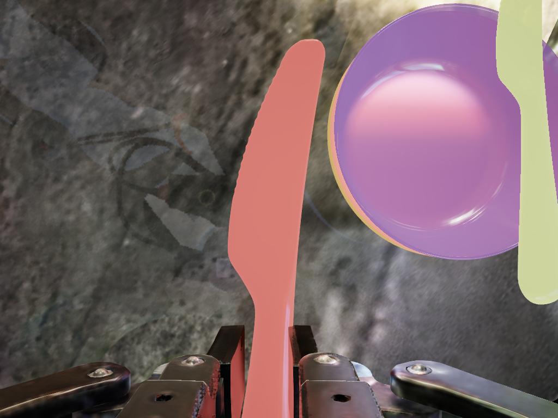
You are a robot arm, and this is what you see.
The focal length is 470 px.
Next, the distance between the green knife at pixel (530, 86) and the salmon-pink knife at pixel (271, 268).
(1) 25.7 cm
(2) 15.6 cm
2
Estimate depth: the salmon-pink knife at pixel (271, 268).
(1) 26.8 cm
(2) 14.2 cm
2
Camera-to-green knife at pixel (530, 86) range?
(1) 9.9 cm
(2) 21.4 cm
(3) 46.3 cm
2
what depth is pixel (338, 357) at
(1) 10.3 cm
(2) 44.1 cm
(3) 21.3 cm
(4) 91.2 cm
1
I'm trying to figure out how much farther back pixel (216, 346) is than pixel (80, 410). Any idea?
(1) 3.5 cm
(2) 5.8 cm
1
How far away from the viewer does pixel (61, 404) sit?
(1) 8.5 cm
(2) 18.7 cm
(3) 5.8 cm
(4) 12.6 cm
1
